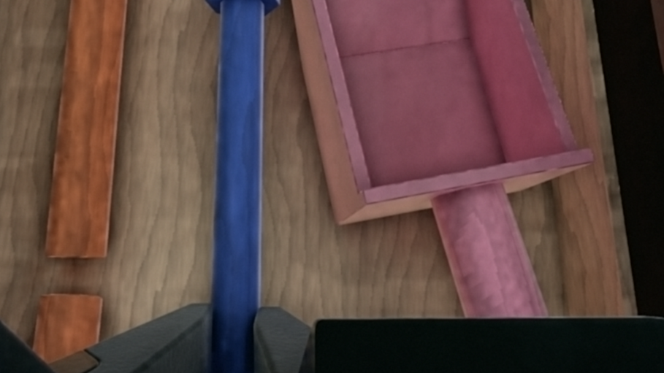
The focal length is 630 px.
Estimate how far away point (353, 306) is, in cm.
14.7
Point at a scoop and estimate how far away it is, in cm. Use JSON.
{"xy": [457, 68], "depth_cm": 16.3}
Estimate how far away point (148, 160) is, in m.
0.15
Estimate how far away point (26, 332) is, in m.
0.14
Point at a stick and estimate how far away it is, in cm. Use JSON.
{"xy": [91, 44], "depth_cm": 14.3}
